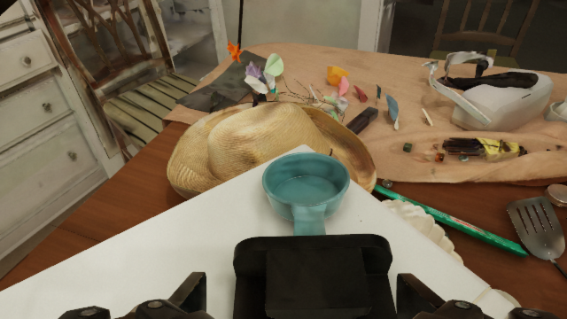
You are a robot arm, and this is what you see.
the slotted metal spatula located at (555, 244) to the chair located at (131, 106) dist ... 1456 mm
farther from camera (the slotted metal spatula located at (555, 244) vs the drawer located at (39, 182)) ... the drawer
the chair located at (131, 106) camera distance ... 1489 mm
the white vr headset located at (503, 107) camera range ... 651 mm
larger camera distance the surface at (80, 311) or the surface at (75, 11) ... the surface at (75, 11)
relative depth the surface at (58, 121) wrt the surface at (237, 261) ... 1291 mm
the surface at (313, 177) camera distance ... 329 mm
sensor-to-surface at (393, 81) distance ... 866 mm
